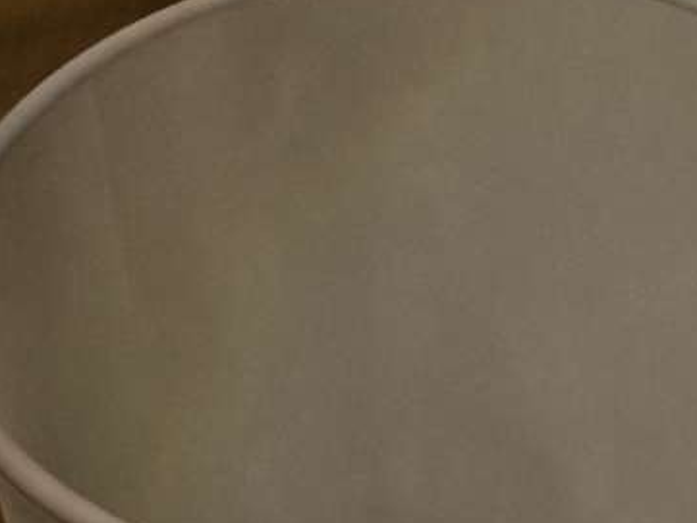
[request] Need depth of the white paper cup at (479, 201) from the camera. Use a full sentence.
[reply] The camera's distance to the white paper cup at (479, 201) comes out to 0.406 metres.
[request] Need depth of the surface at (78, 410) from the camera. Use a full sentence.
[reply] The camera's distance to the surface at (78, 410) comes out to 0.392 metres.
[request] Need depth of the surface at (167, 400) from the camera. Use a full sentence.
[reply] The camera's distance to the surface at (167, 400) comes out to 0.404 metres.
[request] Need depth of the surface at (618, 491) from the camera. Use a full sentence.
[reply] The camera's distance to the surface at (618, 491) comes out to 0.420 metres.
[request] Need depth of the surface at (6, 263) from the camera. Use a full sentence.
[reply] The camera's distance to the surface at (6, 263) comes out to 0.373 metres.
